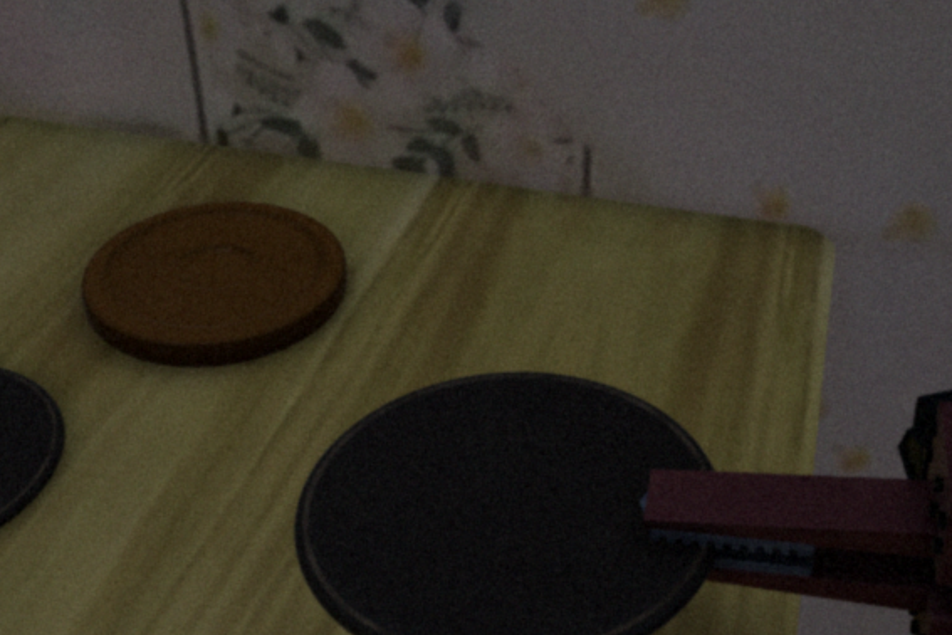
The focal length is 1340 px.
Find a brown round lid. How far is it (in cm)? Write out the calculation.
Position in the image: (178, 316)
Edge pixels: (82, 300), (345, 268)
Span in pixels = sqrt((345 - 82)^2 + (300 - 268)^2) = 265 px
Actual span ≈ 10.9 cm
Distance = focal length * actual span / span in pixels = 1340 * 10.9 / 265 = 55.1 cm
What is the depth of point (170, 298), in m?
0.560
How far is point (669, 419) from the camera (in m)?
0.374
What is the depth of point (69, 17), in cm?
67.0
